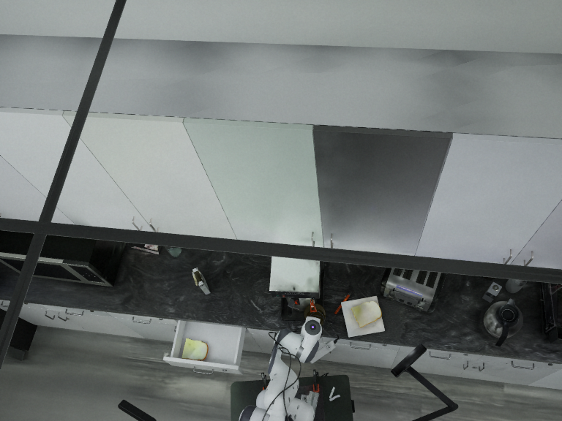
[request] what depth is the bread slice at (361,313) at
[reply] roughly 276 centimetres
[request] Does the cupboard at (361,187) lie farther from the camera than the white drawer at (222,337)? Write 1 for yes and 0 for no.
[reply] 0
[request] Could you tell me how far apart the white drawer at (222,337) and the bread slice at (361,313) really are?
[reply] roughly 77 centimetres
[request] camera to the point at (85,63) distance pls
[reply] roughly 183 centimetres
